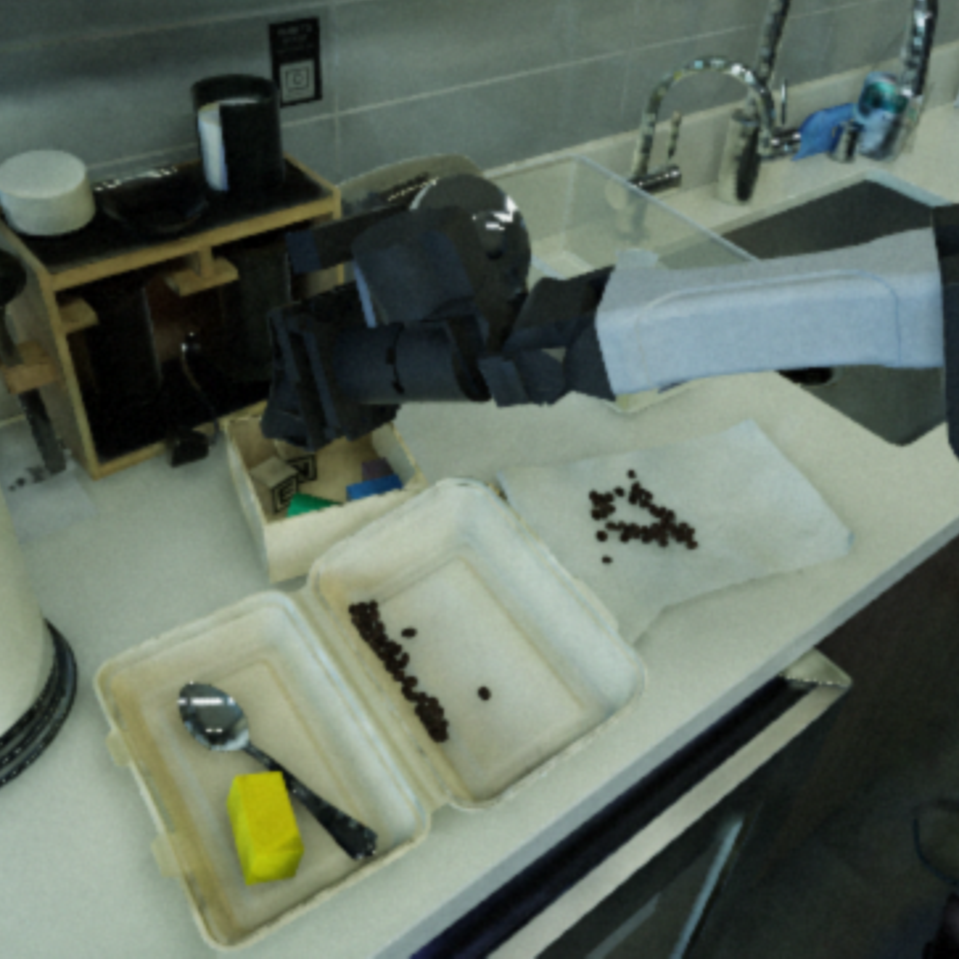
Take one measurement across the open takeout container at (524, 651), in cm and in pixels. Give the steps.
True size ≈ 30.8 cm
Opposite edges: (153, 816), (578, 577)
Size in pixels = √((578 - 153)² + (816 - 577)²) = 488 px
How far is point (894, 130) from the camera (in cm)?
144.2
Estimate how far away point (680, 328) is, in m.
0.547
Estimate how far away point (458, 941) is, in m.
0.616
